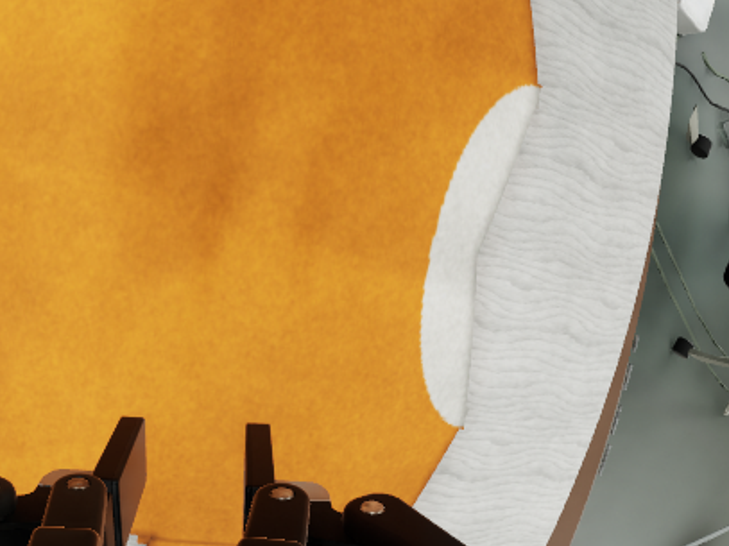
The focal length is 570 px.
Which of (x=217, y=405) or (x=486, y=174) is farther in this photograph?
(x=486, y=174)

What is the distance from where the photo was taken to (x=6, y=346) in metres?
0.187

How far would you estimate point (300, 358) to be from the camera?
0.229 meters

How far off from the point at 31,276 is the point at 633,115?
0.960ft

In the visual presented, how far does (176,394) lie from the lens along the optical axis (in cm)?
21.4

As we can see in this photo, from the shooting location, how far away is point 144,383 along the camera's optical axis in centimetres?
20.9

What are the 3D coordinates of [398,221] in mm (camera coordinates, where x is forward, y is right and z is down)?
(232, 14, -21)

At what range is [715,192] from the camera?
146.9 cm

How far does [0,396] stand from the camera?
189 millimetres

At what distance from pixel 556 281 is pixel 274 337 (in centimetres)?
14.1

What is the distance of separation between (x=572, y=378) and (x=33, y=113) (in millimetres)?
282

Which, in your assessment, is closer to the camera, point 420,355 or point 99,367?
point 99,367

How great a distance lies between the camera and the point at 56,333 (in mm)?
193

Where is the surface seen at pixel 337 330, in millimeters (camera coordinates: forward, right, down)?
(232, -11, 23)

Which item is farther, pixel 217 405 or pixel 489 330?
pixel 489 330

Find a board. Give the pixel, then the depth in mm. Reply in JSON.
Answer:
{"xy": [563, 208], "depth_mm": 265}

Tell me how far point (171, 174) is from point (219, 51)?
0.050 metres

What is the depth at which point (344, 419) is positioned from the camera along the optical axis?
242 mm
